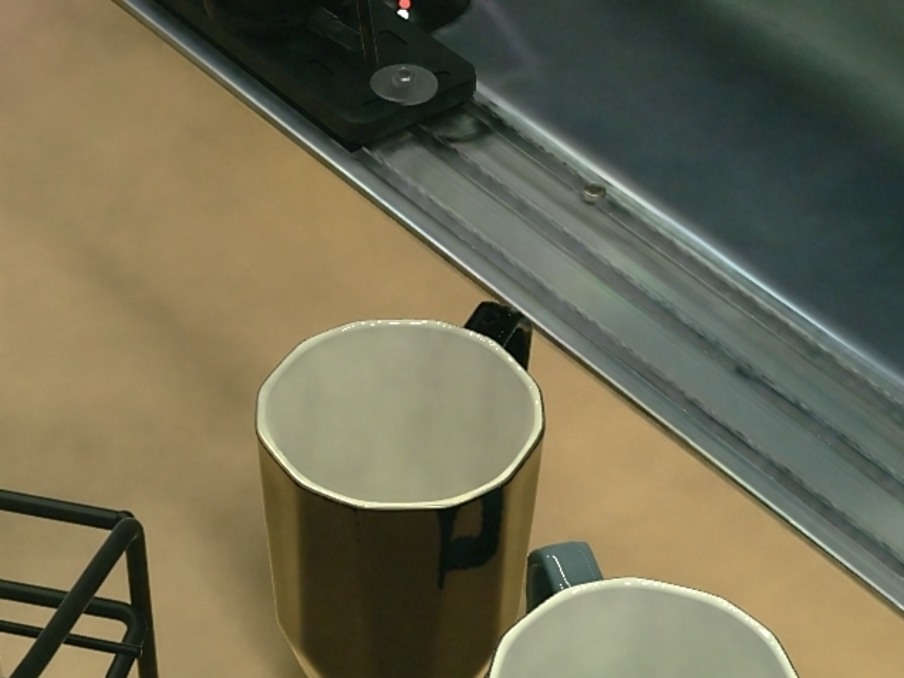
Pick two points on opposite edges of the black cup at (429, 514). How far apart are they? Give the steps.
Real size: about 8.0 cm
Edge pixels: (266, 533), (535, 503)
Apparent size = sqrt((535 - 266)^2 + (533 - 503)^2) = 271 px
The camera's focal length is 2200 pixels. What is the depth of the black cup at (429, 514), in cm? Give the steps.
Depth = focal length * real size / apparent size = 2200 * 8.0 / 271 = 64.9 cm
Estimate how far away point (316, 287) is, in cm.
86.1
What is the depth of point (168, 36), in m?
0.994
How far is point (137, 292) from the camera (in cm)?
85.3
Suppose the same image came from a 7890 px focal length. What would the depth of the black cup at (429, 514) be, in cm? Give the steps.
Depth = focal length * real size / apparent size = 7890 * 8.0 / 271 = 232.9 cm
